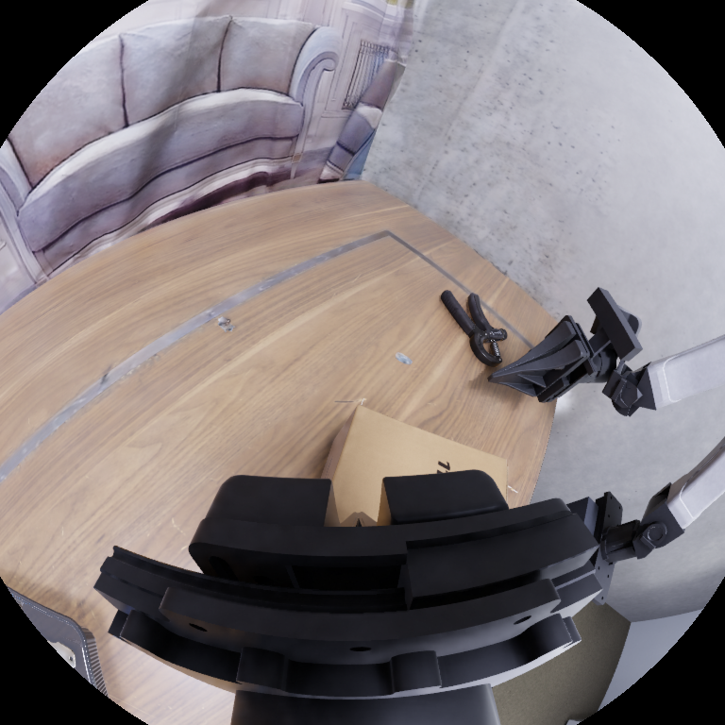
(1) does the spot at pixel [448, 452] fall within 0.3 m of gripper tips
Write 1 for yes and 0 for no.
Solution: 1
(2) Q: fingertip offset to the black grip trainer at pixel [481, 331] in gripper frame (m)?
Solution: Right by 0.210 m; up by 0.022 m; forward by 0.331 m
(3) Please say distance from gripper finger tip until the spot at pixel [268, 447]. (Unit: m)
Solution: Approximately 0.151 m
(4) tcp to the spot at pixel [338, 428] along the approach axis, how far
(Unit: m)
Solution: Approximately 0.155 m
(5) Need the left-right offset of the spot at pixel [338, 428] wrt the fingertips. (Unit: m)
Solution: Left by 0.018 m
